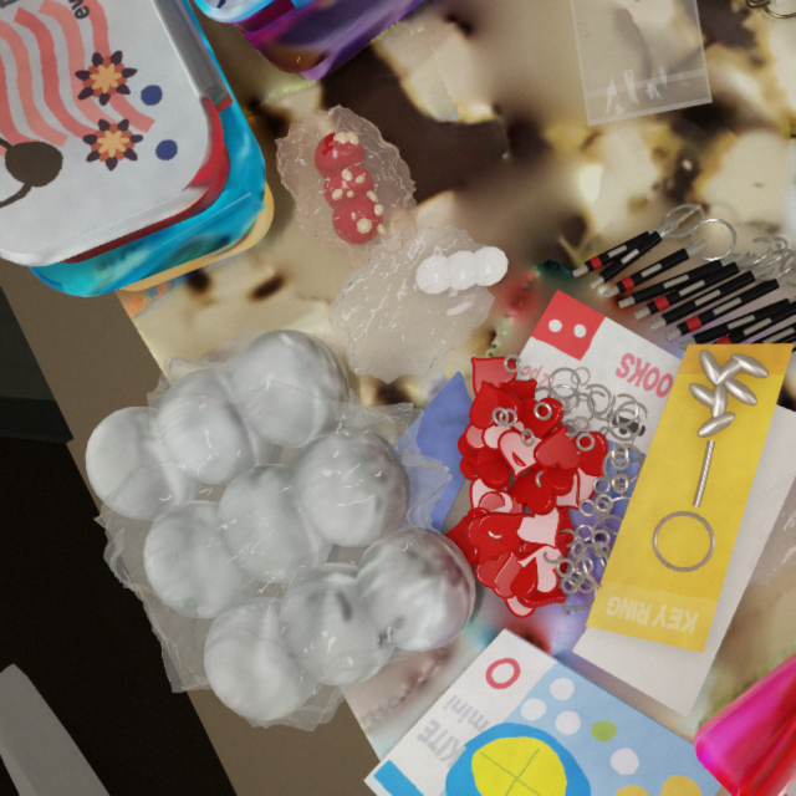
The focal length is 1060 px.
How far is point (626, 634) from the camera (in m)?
0.556
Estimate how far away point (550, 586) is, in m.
0.562
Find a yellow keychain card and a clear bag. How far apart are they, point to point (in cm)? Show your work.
Yellow keychain card: pixel (685, 578), depth: about 55.3 cm
Clear bag: pixel (392, 311), depth: about 59.4 cm
Gap in the image plane: about 20.8 cm
Depth gap = 59.4 - 55.3 = 4.1 cm
Total distance = sqrt(gap in the image plane^2 + depth gap^2) = sqrt(20.8^2 + 4.1^2) = 21.2 cm
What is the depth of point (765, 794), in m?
0.464
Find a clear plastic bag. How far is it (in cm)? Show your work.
Pixel: (352, 200)
Edges: (320, 109), (375, 254)
Apparent size = sqrt((375 - 320)^2 + (254 - 109)^2) = 155 px
Actual size: about 8.9 cm
Depth = focal length * actual size / apparent size = 1060 * 8.9 / 155 = 60.9 cm
